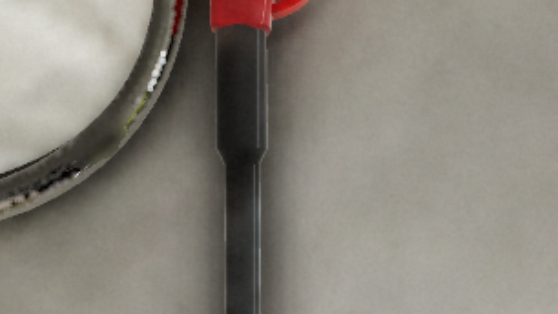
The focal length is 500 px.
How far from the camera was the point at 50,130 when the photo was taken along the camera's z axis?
4.68 inches

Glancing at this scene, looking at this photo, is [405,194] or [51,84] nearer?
[51,84]

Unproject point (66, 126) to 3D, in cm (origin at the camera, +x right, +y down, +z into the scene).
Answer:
(-5.1, -0.7, 12.5)

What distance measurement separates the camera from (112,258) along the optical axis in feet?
0.482

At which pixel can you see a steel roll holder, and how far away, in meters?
[141,97], 0.138 meters

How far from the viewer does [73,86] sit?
10.9 centimetres

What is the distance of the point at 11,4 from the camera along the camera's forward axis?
0.240 ft

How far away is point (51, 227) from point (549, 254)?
14.8 cm

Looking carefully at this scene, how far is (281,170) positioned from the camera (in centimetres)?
15.0

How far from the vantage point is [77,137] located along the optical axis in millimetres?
137

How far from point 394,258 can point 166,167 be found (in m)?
0.073

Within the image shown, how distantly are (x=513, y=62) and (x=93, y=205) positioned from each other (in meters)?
0.133

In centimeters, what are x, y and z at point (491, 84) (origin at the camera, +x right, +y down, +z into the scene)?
(6.6, -2.2, 15.3)

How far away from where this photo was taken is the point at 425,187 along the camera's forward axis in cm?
15.1

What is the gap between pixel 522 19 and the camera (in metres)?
0.154

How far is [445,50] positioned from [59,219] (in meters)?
0.125
